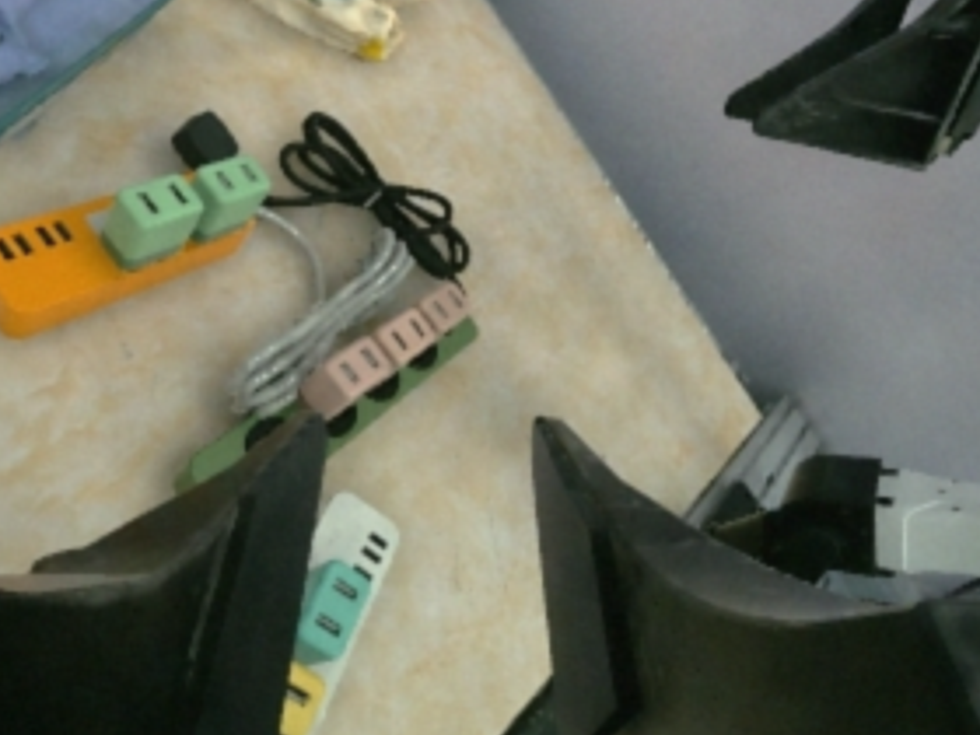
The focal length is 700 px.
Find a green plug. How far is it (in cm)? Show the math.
Location: (159, 208)
Endpoints: (98, 240), (202, 201)
Size in pixels = √((202 - 98)² + (240 - 201)²) = 111 px
True size ≈ 6.0 cm
Distance from the camera = focal length · true size / size in pixels = 700 · 6.0 / 111 = 37.8 cm
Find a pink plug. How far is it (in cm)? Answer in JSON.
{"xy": [404, 348], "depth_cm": 42.1}
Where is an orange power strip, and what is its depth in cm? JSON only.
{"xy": [22, 299], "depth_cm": 34.9}
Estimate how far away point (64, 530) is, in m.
0.343
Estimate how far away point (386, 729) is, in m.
0.390
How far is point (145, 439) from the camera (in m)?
0.385
